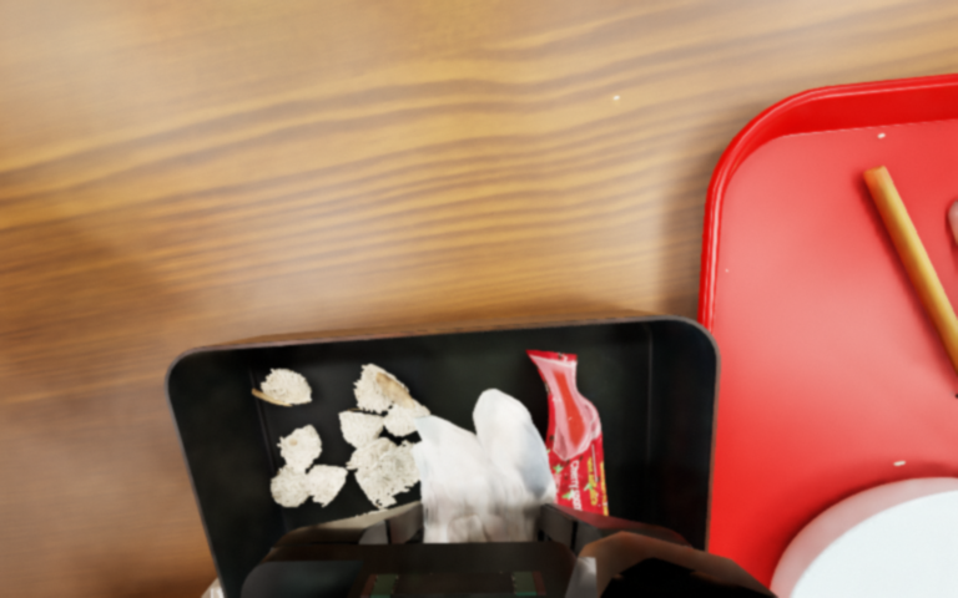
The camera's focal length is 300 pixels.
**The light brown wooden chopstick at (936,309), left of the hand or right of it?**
right

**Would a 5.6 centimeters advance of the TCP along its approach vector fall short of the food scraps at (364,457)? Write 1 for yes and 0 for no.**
0

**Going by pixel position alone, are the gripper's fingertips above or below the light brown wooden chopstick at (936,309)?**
below

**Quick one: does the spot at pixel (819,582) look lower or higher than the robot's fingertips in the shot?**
lower

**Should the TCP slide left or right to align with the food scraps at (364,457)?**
left

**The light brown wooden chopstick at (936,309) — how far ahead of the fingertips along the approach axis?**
~1.0 centimeters

